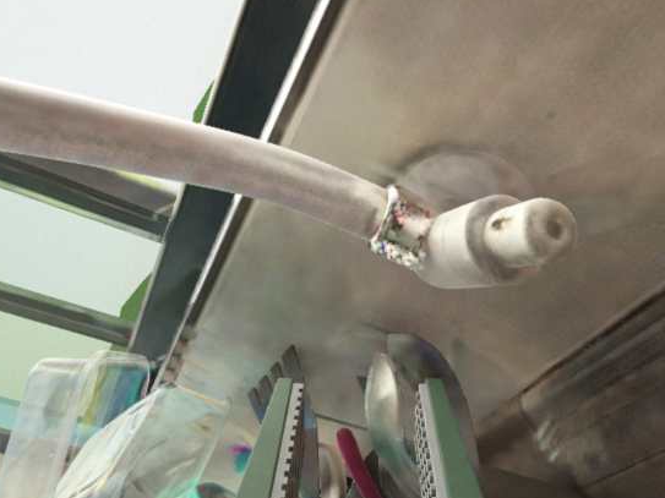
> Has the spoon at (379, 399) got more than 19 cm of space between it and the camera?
yes
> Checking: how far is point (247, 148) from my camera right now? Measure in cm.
about 18.3 cm
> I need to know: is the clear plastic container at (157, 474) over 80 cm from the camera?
no
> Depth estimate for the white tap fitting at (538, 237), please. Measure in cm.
about 14.5 cm
